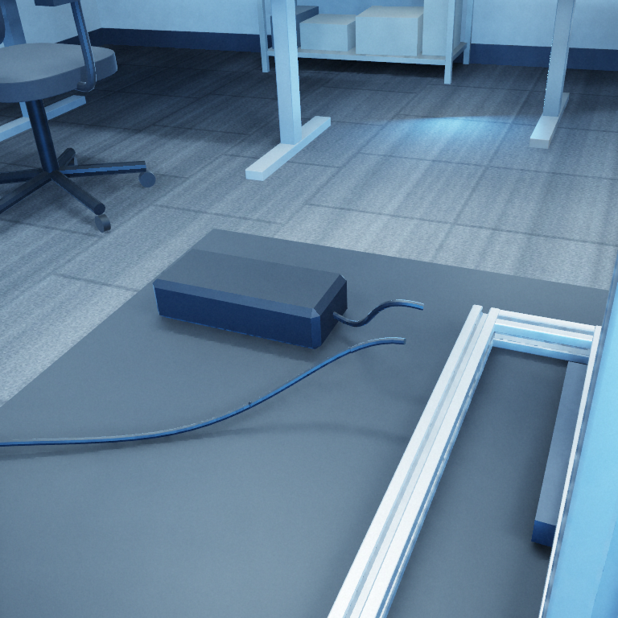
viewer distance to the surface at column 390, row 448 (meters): 0.426
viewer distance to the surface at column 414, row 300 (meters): 0.565
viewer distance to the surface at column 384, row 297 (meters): 0.571
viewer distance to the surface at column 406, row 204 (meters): 2.314
